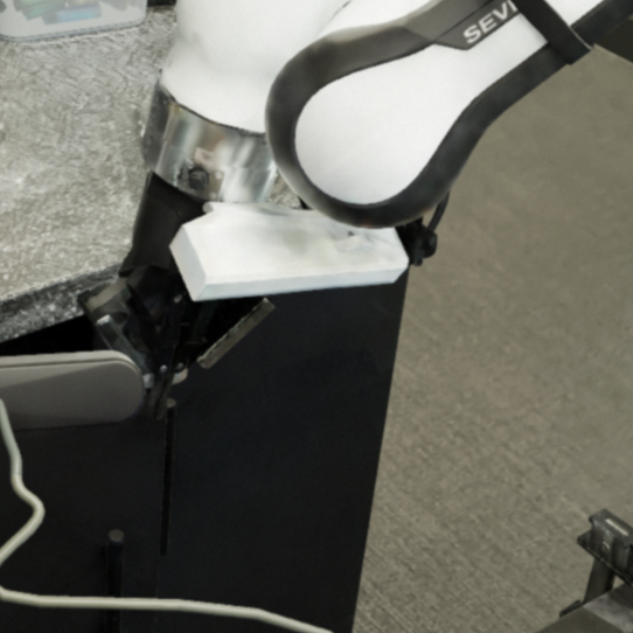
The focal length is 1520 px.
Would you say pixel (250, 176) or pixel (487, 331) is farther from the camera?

pixel (487, 331)

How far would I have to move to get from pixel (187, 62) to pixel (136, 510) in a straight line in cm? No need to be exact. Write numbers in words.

thirty-seven centimetres

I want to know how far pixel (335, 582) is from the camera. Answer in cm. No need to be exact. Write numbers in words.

one hundred fifty-one centimetres

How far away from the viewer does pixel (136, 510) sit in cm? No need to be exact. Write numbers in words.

one hundred seven centimetres

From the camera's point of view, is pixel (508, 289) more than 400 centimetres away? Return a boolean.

false

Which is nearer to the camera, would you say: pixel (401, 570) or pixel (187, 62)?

pixel (187, 62)

